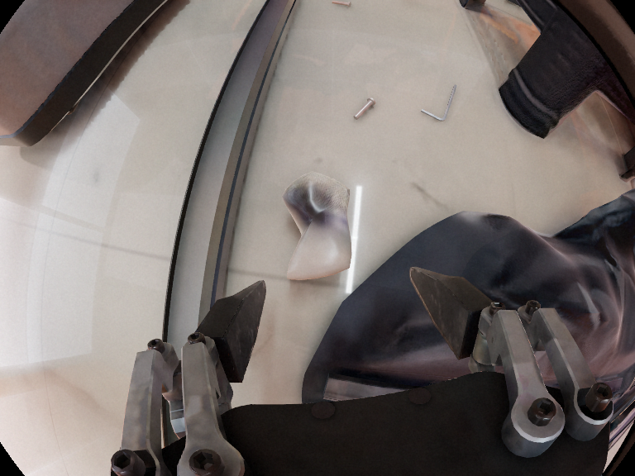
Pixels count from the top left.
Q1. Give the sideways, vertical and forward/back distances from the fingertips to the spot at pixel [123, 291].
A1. left by 21.9 cm, down by 5.8 cm, forward by 7.5 cm

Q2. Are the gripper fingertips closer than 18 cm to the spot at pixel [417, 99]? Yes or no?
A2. no

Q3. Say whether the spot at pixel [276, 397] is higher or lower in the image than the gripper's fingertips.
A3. lower

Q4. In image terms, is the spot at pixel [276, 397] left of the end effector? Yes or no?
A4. yes

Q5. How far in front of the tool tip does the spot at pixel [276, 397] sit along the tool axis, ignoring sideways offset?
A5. 3.0 cm

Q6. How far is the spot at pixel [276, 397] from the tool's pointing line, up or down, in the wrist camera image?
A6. down by 13.3 cm

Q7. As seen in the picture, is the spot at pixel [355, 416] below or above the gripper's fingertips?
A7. below

